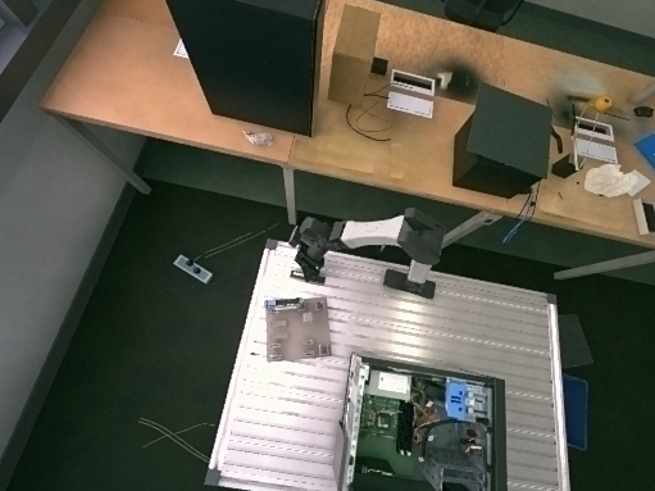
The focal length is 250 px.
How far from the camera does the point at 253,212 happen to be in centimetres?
186.9

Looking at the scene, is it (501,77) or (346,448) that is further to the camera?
(501,77)

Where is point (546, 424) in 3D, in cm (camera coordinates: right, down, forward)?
(78.4, 64.4, 81.2)

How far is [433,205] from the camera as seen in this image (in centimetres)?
204.7

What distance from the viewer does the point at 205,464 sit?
1322mm

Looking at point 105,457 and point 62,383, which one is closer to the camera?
point 105,457

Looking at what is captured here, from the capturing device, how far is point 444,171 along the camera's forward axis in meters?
1.229

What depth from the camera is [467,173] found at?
1.106 meters

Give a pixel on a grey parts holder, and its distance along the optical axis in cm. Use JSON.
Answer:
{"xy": [299, 339], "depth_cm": 84.4}

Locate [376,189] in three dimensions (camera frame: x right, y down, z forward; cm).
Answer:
(40.5, -43.7, 204.3)

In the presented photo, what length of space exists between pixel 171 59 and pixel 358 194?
132.7 cm

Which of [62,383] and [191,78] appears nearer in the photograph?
[191,78]

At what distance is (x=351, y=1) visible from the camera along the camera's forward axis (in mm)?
1552

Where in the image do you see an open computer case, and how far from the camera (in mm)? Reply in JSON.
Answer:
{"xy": [365, 469], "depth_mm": 634}

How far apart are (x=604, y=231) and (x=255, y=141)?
1.737m

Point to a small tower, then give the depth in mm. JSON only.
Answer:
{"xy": [496, 181], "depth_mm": 1115}

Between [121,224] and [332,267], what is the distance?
5.411ft

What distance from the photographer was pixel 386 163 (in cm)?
120.8

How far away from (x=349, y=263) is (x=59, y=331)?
1.736 metres

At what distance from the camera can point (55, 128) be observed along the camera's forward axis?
1285 millimetres
